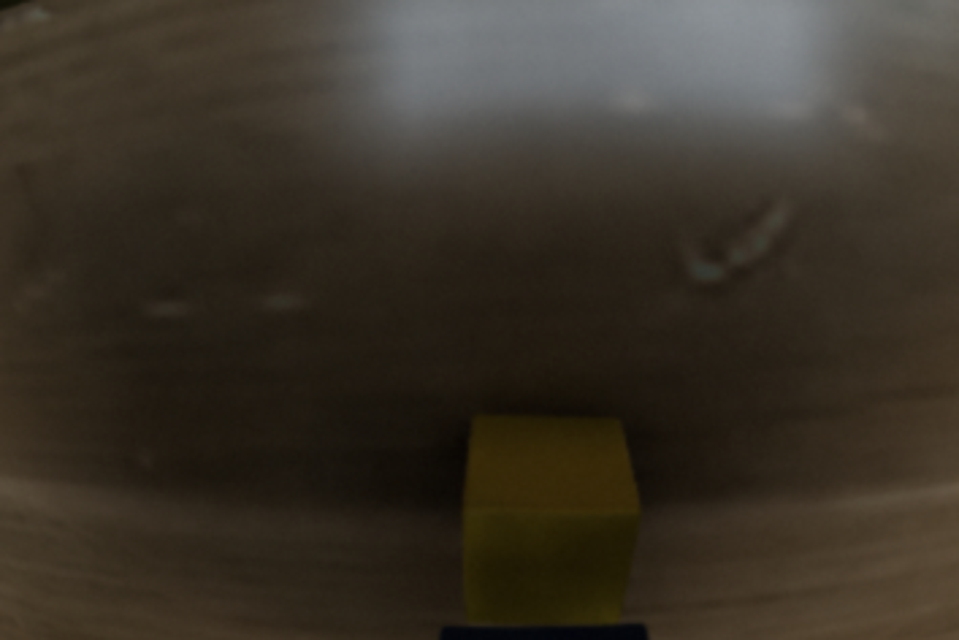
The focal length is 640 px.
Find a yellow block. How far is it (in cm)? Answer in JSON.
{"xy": [543, 551], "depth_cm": 9.6}
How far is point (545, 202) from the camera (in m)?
0.10
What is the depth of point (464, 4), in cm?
8.5
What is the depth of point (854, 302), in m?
0.11
